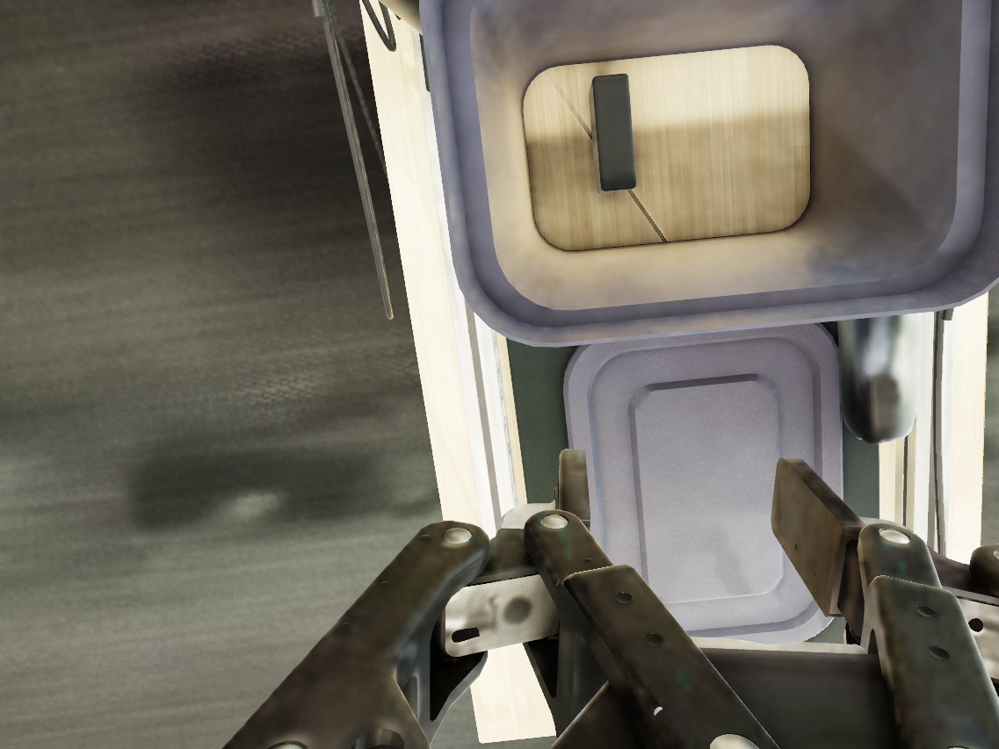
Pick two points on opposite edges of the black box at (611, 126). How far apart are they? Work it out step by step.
Real size ≈ 9.9 cm
Edges: (607, 74), (616, 192)
Size in pixels = √((616 - 607)² + (192 - 74)²) = 118 px
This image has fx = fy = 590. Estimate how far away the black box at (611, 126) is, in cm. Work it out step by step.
Distance = focal length · real size / size in pixels = 590 · 9.9 / 118 = 49.5 cm
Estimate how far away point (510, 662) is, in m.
0.70
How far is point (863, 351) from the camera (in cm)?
56.0
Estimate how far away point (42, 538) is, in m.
1.46
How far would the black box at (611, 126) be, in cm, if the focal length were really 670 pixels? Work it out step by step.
Distance = focal length · real size / size in pixels = 670 · 9.9 / 118 = 56.2 cm
